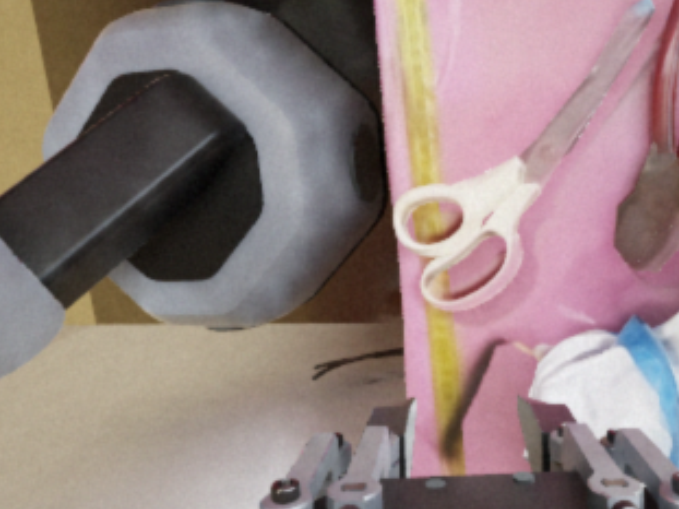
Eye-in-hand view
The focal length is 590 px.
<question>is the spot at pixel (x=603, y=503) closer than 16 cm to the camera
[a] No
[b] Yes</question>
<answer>b</answer>
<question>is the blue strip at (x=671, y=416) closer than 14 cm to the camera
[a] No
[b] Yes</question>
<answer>a</answer>
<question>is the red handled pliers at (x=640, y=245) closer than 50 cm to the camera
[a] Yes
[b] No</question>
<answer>a</answer>
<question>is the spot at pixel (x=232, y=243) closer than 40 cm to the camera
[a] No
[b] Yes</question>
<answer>a</answer>
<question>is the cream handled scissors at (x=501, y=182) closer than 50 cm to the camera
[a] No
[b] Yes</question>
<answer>b</answer>
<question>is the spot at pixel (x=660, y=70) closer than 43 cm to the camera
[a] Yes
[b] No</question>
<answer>a</answer>
